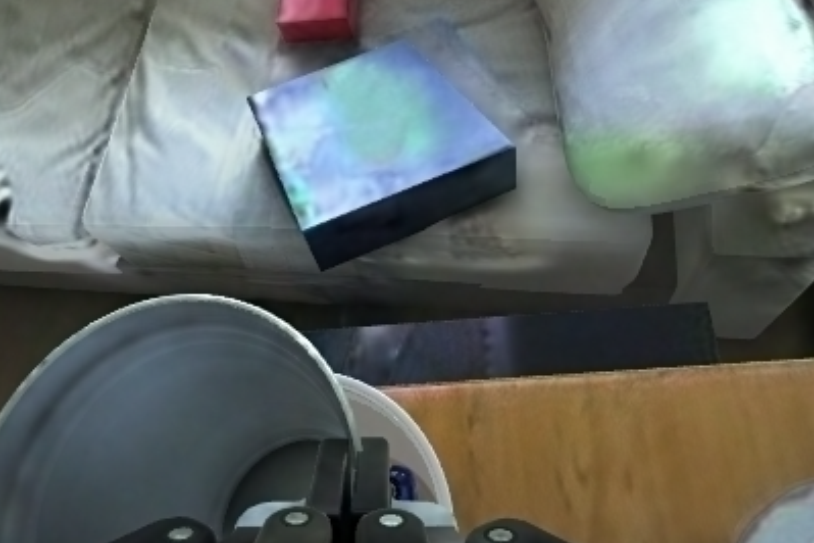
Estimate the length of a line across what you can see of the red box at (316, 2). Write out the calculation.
Actual size ~ 12.8 cm
Opposite edges: (279, 5), (356, 0)
Size in pixels = sqrt((356 - 279)**2 + (5 - 0)**2) = 77 px
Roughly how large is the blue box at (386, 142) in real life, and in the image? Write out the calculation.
Actual size ~ 29.0 cm
Opposite edges: (282, 185), (474, 106)
Size in pixels = sqrt((474 - 282)**2 + (185 - 106)**2) = 208 px
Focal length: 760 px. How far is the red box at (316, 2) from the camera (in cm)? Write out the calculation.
Distance from the camera = focal length * actual size / size in pixels = 760 * 12.8 / 77 = 126.3 cm
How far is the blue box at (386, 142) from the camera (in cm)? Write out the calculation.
Distance from the camera = focal length * actual size / size in pixels = 760 * 29.0 / 208 = 106.0 cm
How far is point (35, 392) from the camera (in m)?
0.191
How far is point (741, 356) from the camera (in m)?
1.288
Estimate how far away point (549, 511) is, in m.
0.389
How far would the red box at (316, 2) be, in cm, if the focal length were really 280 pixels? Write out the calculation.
Distance from the camera = focal length * actual size / size in pixels = 280 * 12.8 / 77 = 46.5 cm
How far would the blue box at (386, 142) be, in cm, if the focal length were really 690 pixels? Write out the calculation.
Distance from the camera = focal length * actual size / size in pixels = 690 * 29.0 / 208 = 96.2 cm
